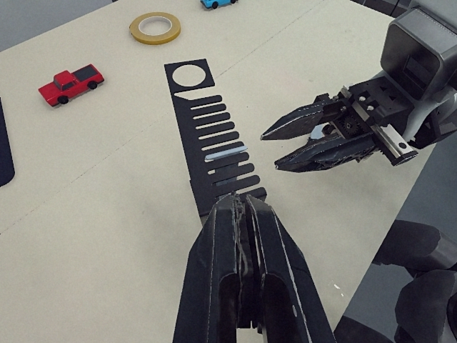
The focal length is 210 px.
In the pointing direction, the distance still to close between the jaws and the red toy car located at 67,88 is 0.32 m.
Before approaching the red toy car located at 67,88, the arm must first move 0.30 m left and 0.02 m up.
Centering the tool tip on the black stand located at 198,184 calls for a sideways translation of 0.03 m left.
In the end effector's own frame, reaching the spot at 11,330 takes a move of 0.26 m left, 0.22 m down and 0.04 m forward.
The forward distance from the fingertips along the gripper's pointing direction to the black stand is 0.03 m.
With respect to the fingers, the spot at 334,189 is located on the right.
